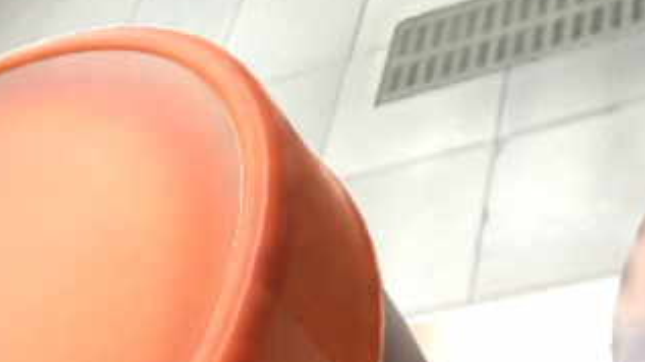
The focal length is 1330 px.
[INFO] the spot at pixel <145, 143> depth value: 18 centimetres
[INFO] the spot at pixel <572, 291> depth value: 34 centimetres
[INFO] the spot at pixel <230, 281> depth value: 15 centimetres
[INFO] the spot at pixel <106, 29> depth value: 21 centimetres
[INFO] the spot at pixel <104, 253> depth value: 17 centimetres
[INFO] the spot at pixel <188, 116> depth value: 18 centimetres
